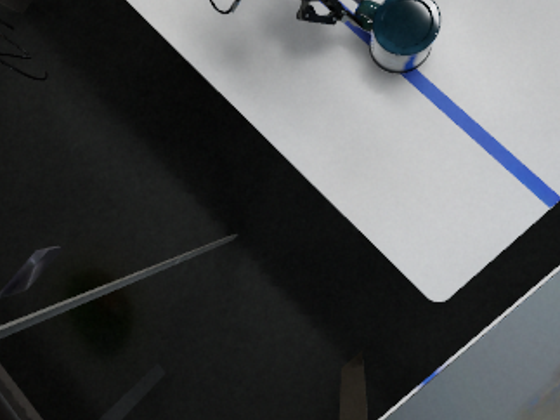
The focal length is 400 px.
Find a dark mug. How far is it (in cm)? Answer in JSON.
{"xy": [394, 39], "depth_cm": 58.8}
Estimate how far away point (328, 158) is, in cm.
69.6
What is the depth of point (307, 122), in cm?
70.5
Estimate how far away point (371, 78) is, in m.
0.682
